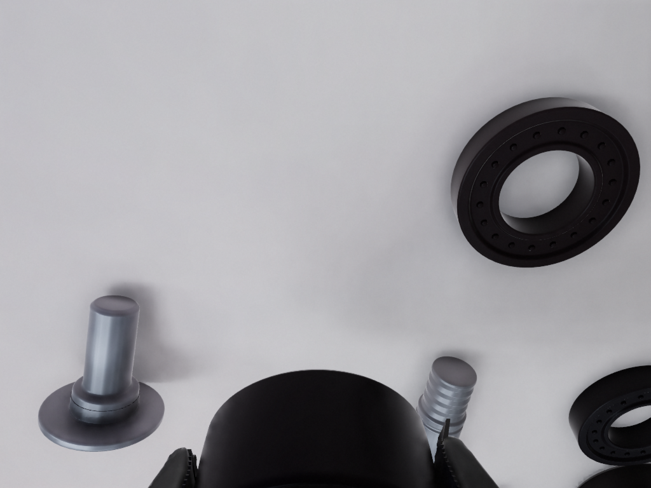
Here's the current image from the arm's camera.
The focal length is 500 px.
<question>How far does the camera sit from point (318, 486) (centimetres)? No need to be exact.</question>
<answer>Around 11 centimetres.</answer>
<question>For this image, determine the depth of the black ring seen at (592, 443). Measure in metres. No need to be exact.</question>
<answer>Maybe 0.17 metres.</answer>
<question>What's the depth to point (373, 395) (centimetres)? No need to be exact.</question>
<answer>I'd estimate 9 centimetres.</answer>
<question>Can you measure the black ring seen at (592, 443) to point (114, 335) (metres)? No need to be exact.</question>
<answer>About 0.16 metres, straight-line.</answer>
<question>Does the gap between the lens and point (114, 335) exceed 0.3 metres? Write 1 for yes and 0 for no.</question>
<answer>0</answer>
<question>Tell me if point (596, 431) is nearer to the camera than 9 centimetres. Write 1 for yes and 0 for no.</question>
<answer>0</answer>
